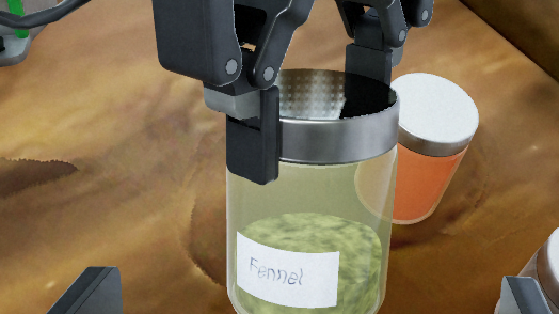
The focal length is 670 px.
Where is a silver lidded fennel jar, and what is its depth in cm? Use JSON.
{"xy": [305, 282], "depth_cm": 26.1}
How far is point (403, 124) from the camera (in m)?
0.471
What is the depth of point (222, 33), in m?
0.204
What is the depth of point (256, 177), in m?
0.245
